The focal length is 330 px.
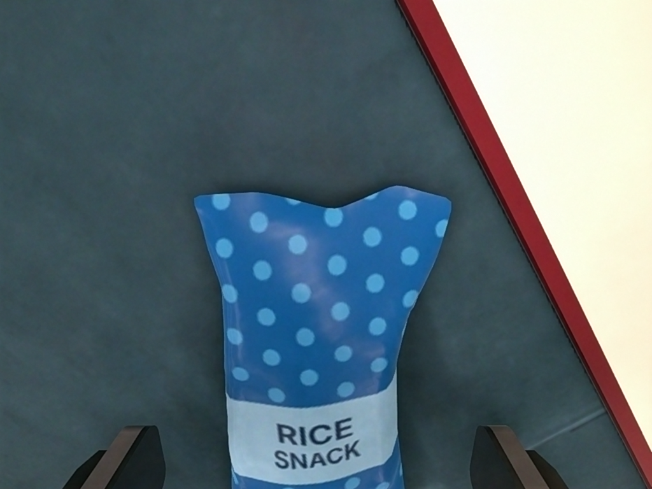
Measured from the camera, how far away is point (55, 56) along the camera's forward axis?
0.076m

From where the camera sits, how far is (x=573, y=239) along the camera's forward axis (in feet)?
0.284

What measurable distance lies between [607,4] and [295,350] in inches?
4.02

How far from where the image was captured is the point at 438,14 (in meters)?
0.070

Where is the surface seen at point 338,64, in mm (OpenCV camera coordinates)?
(3, -41, 77)

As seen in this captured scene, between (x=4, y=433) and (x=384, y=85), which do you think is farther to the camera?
(x=4, y=433)

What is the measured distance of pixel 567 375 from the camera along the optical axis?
105 millimetres

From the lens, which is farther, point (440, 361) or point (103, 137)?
point (440, 361)

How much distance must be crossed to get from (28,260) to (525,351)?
0.146m

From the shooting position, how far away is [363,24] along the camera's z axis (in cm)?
7.4

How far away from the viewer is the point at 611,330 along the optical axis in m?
0.095

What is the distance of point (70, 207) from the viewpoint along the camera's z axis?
0.285ft

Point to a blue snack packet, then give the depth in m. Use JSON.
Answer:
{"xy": [297, 403], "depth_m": 0.085}

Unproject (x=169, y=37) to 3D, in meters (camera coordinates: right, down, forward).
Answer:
(-0.035, -0.046, 0.075)

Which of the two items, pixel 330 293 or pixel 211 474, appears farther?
pixel 211 474

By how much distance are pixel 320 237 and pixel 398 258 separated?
0.020m

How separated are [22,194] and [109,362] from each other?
0.053 metres

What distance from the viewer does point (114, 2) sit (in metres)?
0.072
